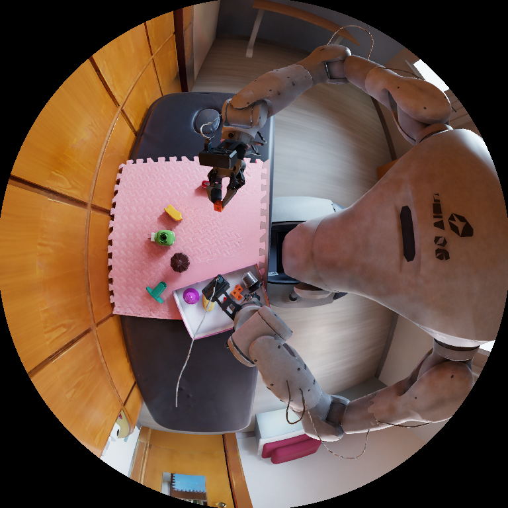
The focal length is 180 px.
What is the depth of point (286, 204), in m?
0.836
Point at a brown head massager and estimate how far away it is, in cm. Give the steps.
Position in the image: (182, 264)
Edges: (180, 252), (180, 273)
Apparent size = 273 − 252 = 21 px
Actual size ≈ 6.6 cm
Depth = focal length × actual size ÷ apparent size = 180 × 6.6 ÷ 21 = 56.6 cm
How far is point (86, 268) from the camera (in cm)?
37.9
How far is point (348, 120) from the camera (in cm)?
134.5
